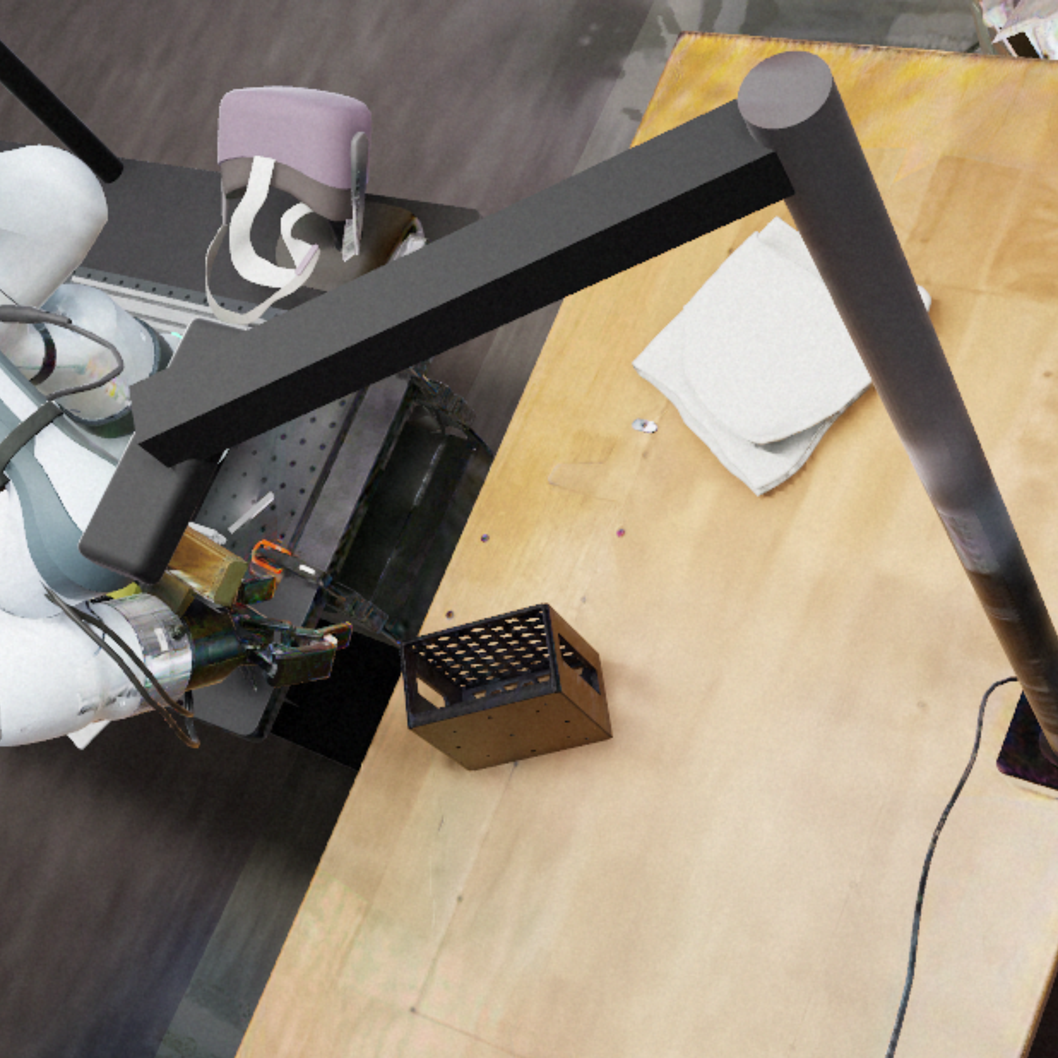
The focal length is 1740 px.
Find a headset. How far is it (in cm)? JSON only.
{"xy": [293, 160], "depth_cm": 170.0}
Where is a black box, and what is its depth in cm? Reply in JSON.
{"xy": [543, 706], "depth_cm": 140.7}
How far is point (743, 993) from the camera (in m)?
1.36
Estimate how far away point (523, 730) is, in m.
1.45
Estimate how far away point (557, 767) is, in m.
1.50
